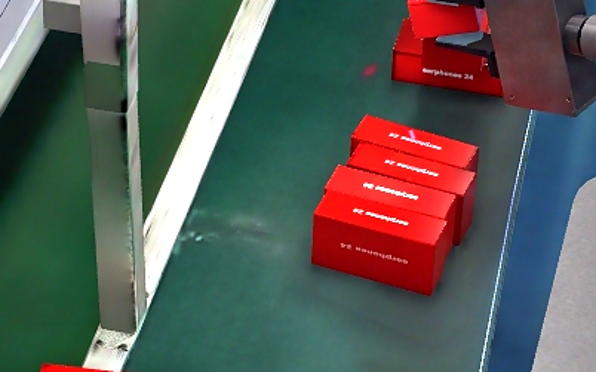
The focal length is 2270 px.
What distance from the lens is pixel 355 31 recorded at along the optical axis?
251.3cm

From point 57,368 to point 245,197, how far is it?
14.41 inches

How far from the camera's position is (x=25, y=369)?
81.99 inches

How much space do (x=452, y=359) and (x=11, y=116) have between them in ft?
1.89

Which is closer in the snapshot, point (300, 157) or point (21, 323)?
point (21, 323)

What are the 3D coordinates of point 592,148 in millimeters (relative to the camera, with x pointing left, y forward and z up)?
(-435, 3354, 55)

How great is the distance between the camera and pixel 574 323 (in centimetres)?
241.9

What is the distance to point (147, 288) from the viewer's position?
85.09 inches

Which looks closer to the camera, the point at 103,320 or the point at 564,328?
the point at 103,320

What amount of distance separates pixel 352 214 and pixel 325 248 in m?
0.05

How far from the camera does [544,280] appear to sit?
122.69 inches

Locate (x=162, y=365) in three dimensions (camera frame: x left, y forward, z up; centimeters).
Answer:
(12.4, 208.2, -16.4)

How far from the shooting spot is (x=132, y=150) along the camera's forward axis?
1987 mm

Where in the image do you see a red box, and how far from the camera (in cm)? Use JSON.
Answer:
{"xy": [433, 148], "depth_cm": 224.4}

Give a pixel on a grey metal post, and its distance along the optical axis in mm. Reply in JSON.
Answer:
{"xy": [106, 85], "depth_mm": 1927}

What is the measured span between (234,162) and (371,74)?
0.21 metres

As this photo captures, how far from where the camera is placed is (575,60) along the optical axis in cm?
208.5

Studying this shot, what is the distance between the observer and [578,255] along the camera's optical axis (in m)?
2.51
